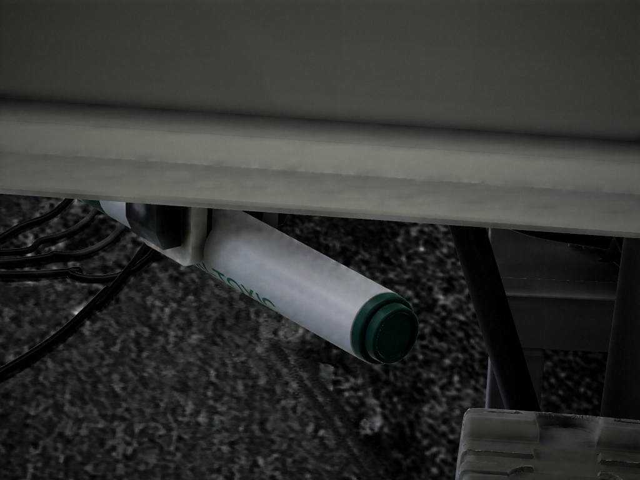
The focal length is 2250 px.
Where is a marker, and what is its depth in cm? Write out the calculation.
Pixel: (387, 329)
Edges: (290, 319), (324, 255)
Apparent size = sqrt((324 - 290)^2 + (319 - 255)^2) = 72 px
Real size ≈ 1.7 cm
Distance = focal length * real size / apparent size = 2250 * 1.7 / 72 = 53.1 cm
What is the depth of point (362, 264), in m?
1.651
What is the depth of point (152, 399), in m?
1.557
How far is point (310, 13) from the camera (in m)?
0.386
